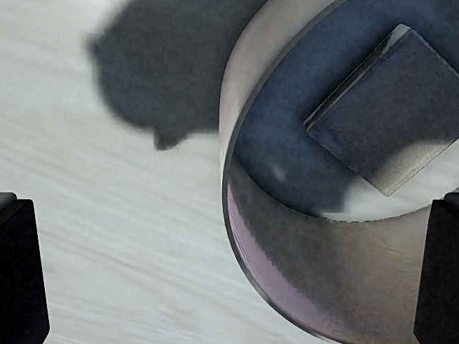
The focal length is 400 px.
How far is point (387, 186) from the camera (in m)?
0.154
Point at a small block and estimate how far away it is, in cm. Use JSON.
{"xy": [401, 99], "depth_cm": 13.9}
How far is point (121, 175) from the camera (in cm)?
16.5
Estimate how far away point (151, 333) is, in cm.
20.4
